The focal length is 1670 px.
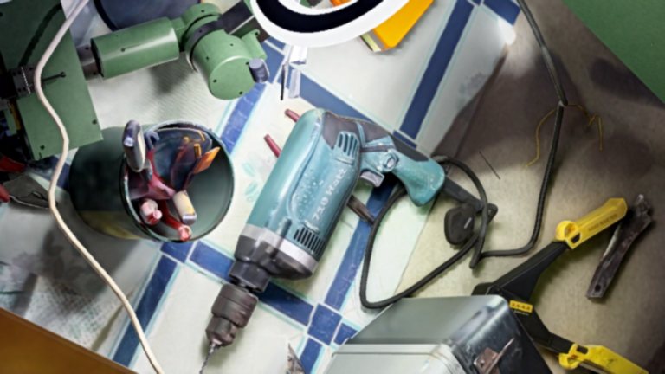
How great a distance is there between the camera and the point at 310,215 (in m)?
1.78

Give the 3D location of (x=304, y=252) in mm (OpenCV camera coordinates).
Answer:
(-30, 70, 1781)

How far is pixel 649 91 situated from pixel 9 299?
89.3 cm

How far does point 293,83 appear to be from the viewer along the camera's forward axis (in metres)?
1.56

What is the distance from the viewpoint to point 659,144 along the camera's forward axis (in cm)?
214.4

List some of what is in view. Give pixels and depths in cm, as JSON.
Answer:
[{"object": "teal power drill", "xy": [319, 138], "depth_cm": 178.7}]

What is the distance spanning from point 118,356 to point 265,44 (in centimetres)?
37.7

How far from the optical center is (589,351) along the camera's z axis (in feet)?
6.71

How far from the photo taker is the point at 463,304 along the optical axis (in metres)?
1.81

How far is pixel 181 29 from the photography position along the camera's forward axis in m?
1.66

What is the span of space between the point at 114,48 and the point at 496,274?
0.60 meters

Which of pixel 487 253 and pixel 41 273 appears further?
pixel 487 253

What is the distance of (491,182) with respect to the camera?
6.565 feet

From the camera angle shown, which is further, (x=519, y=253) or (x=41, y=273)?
(x=519, y=253)

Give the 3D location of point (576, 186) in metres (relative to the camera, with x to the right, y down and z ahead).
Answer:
(0.302, -0.001, 2.071)

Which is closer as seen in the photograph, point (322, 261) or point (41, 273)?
point (41, 273)

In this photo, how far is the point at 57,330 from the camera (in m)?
1.71

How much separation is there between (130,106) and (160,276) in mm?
182
